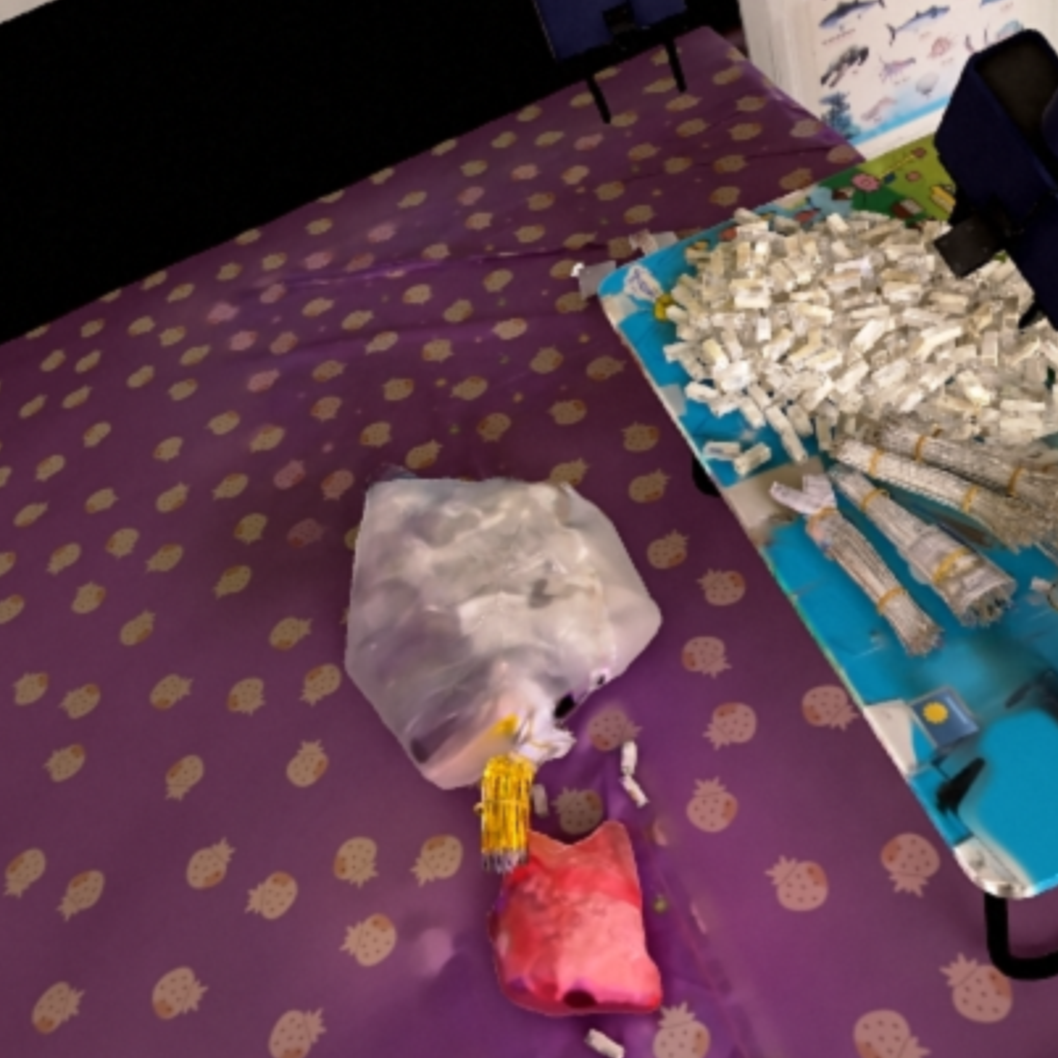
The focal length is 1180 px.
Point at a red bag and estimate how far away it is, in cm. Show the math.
Position in the image: (596, 940)
Endpoints: (487, 926), (642, 916)
Span in pixels = sqrt((642 - 487)^2 + (926 - 916)^2) = 155 px
Real span: about 11.8 cm
Distance from the camera = focal length * real span / span in pixels = 1180 * 11.8 / 155 = 89.8 cm
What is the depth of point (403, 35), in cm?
182.1
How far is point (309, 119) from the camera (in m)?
1.851
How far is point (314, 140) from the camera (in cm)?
187.4
